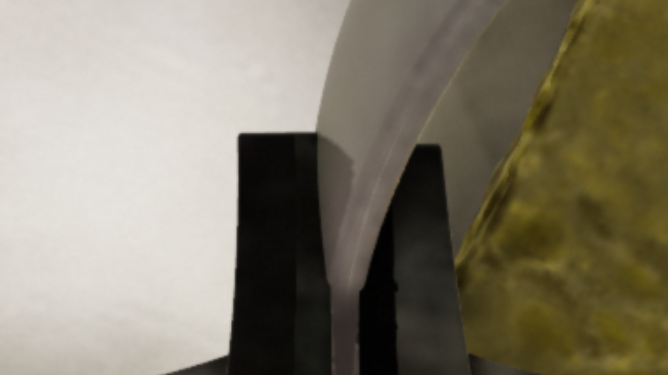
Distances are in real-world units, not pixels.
The segment joining pixel <23, 48> and pixel <27, 20> has a length of 0.4 centimetres.
From the viewpoint of this photo, pixel <183, 254> is 20.2 centimetres away.
The actual distance between pixel <113, 328> and pixel <4, 270> is close to 1.8 centimetres.
The distance separating pixel <183, 254> and pixel <111, 174> is roughly 1.7 centimetres.
Pixel <113, 328> is farther from the camera than pixel <183, 372> by 9.4 centimetres.
The camera sees pixel <23, 48> at a depth of 17.7 centimetres.
